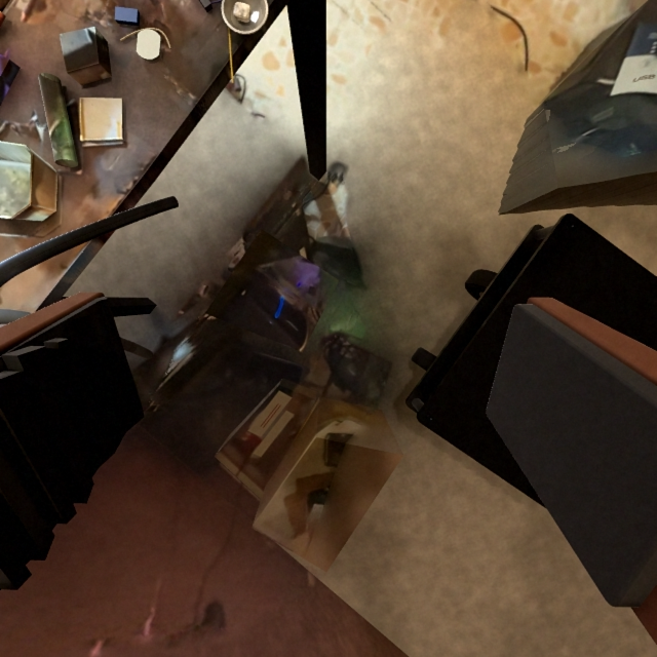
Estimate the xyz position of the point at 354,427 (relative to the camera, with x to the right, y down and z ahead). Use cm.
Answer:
(6.3, 23.8, 80.5)

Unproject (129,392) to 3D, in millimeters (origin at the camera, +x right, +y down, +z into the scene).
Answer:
(-39, 13, 66)

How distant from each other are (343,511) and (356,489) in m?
0.057

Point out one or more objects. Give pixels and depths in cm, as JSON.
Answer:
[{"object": "flat rounded disc", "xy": [147, 48], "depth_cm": 28.0}, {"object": "flat cream square", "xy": [92, 126], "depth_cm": 28.6}, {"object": "round lamp reflector", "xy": [252, 11], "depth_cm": 27.9}]

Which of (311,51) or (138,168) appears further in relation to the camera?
(311,51)

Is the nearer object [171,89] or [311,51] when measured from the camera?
[171,89]

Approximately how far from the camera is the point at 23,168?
0.287 m

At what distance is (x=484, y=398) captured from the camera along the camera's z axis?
631 mm

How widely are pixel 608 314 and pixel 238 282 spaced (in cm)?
71.4

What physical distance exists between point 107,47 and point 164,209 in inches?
5.25

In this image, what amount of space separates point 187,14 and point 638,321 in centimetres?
80.8

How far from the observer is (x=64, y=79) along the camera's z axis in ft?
0.934

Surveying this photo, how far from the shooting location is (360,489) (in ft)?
2.326

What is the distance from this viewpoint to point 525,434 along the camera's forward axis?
57 millimetres

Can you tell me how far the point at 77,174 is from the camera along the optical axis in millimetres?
291

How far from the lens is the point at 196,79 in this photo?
0.935 ft

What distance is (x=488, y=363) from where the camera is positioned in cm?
62.5
